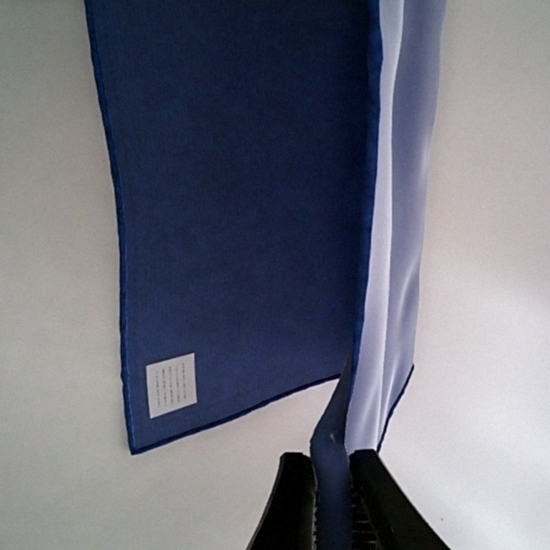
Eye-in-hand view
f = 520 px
The point at <443, 489> and the point at <55, 335>: which is further from the camera?
(A) the point at <55, 335> (B) the point at <443, 489>
B
How far is the point at <60, 339> from me, looking through this camera?
(A) 8.7cm (B) 4.3cm (C) 17.8cm
C
I want to know how far the point at <453, 363> is from the camera.
(A) 50.5cm (B) 92.1cm (C) 27.7cm
C
